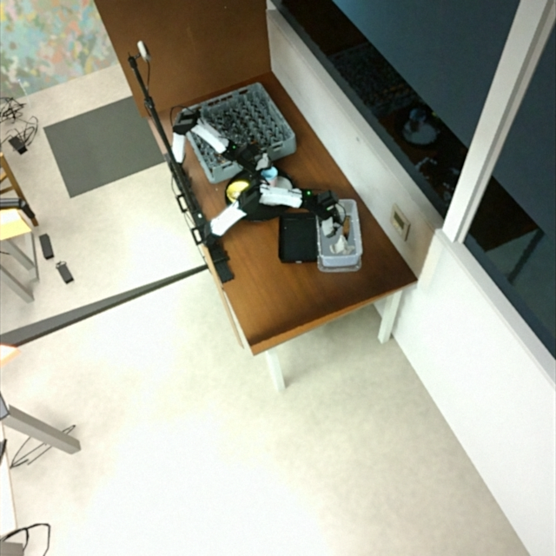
I'd like the distance from the camera to the spot at pixel (153, 507). I need it in meters. Return JSON.
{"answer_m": 2.52}
Find the distance between the grey dishwasher rack located at (286, 148) and the camera. I need it in meters. Return JSON.
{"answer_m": 2.61}
Does the black rectangular bin located at (298, 248) sit beyond the 4m mark from the camera? Return JSON.
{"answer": false}
Estimate depth: the spot at pixel (320, 537). I need it in meters. Return JSON.
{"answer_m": 2.39}
What's the distance from my viewpoint to the spot at pixel (226, 271)? I need it in meters. Return JSON.
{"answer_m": 2.30}
What's the depth of the spot at pixel (424, 380) in this frame? I need it in meters. Return JSON.
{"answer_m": 2.69}
